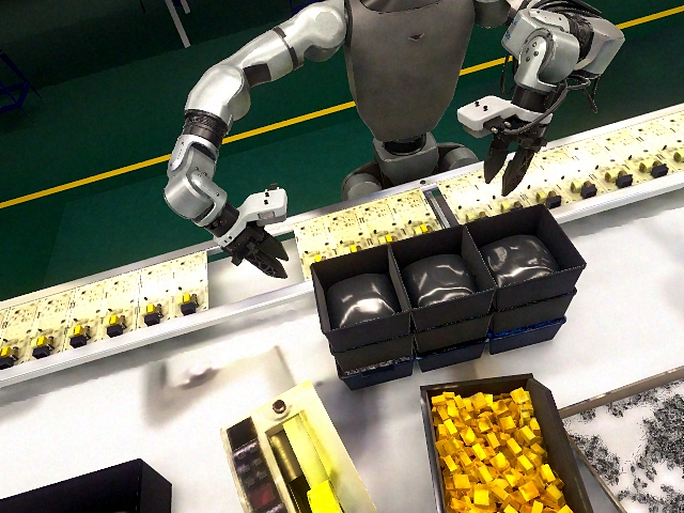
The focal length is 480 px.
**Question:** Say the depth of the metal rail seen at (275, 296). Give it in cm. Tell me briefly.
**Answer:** I'd say 81.9 centimetres.

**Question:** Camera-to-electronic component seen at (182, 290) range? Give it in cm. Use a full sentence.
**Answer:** The camera is 87.1 centimetres from the electronic component seen at (182, 290).

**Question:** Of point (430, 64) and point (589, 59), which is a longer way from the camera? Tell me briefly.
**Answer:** It would be point (430, 64).

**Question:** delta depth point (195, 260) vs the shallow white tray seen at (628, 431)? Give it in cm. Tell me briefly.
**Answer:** Point (195, 260) is 29.9 centimetres farther back.

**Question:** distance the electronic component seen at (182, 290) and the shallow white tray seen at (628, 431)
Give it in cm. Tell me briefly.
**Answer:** I get 72.9 centimetres.

